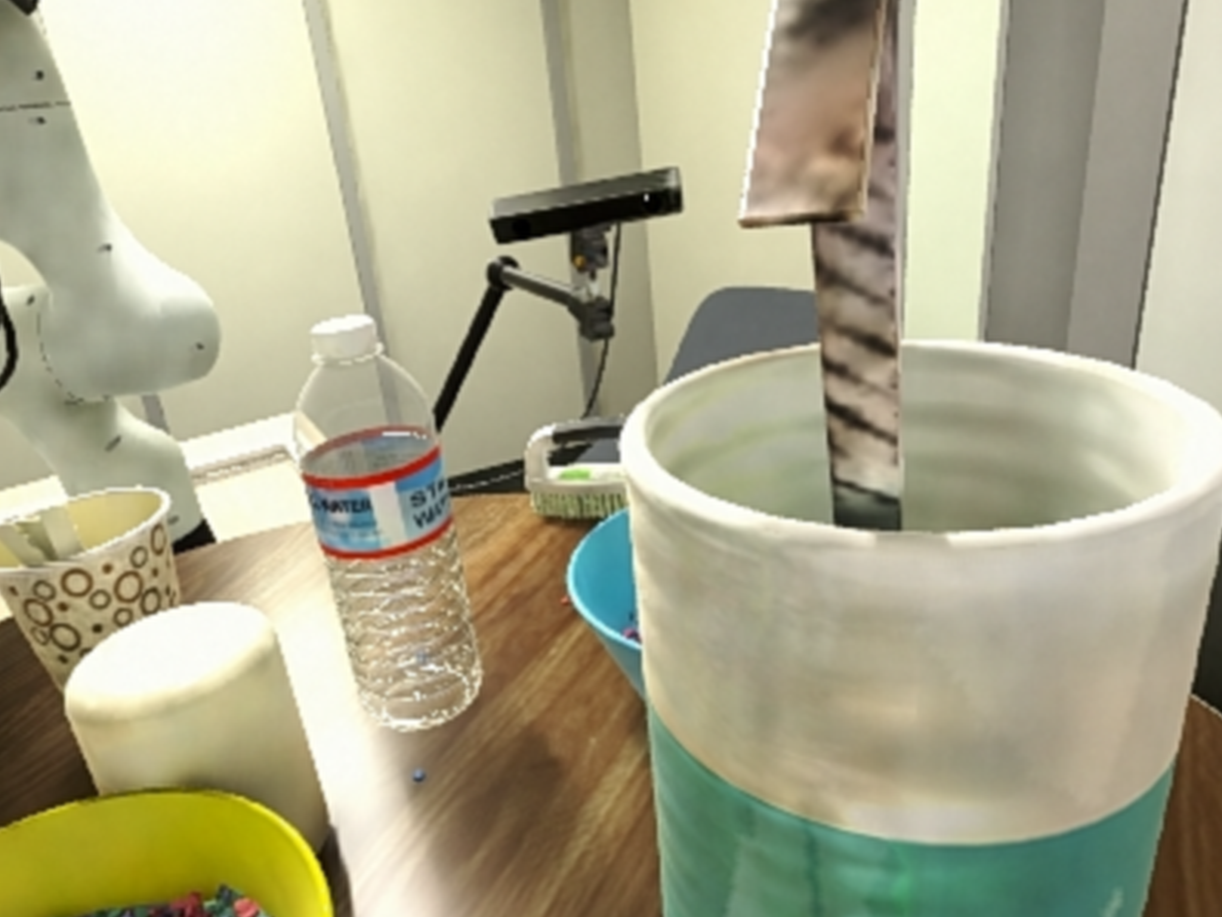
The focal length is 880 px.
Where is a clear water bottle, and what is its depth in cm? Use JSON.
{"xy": [353, 501], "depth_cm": 37.5}
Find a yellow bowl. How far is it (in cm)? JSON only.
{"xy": [223, 835], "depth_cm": 30.4}
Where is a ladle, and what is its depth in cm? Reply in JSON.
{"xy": [822, 121], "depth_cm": 9.2}
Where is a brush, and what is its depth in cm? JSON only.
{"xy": [556, 495], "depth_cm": 63.6}
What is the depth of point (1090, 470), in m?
0.231
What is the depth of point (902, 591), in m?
0.158
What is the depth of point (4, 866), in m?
0.303
